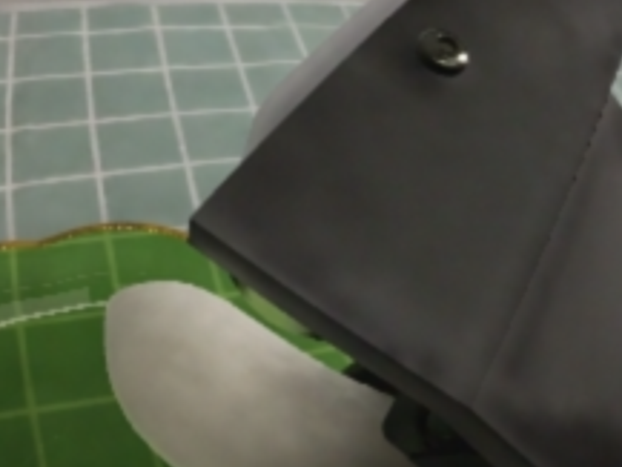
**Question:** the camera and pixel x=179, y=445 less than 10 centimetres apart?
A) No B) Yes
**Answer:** A)

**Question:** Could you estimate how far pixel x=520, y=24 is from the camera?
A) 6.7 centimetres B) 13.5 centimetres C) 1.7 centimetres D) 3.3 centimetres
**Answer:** A)

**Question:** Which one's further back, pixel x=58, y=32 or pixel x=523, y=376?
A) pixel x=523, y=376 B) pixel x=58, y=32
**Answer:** B)

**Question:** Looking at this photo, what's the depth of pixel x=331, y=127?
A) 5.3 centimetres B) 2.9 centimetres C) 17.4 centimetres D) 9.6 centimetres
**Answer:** A)

